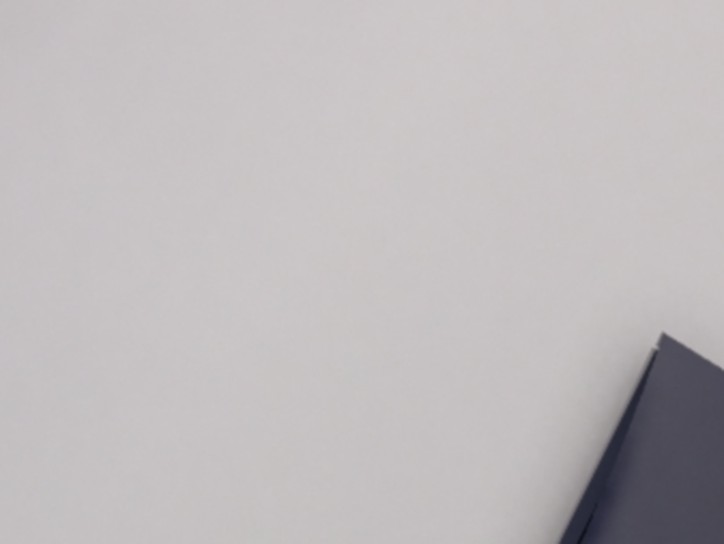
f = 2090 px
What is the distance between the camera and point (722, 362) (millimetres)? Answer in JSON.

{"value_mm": 240}

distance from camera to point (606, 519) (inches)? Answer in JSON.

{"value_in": 8.6}

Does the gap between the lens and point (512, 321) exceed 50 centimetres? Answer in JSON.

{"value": false}

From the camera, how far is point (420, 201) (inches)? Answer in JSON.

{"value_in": 9.1}

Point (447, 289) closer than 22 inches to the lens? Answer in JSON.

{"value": true}

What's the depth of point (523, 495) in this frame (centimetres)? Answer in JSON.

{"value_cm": 23.2}

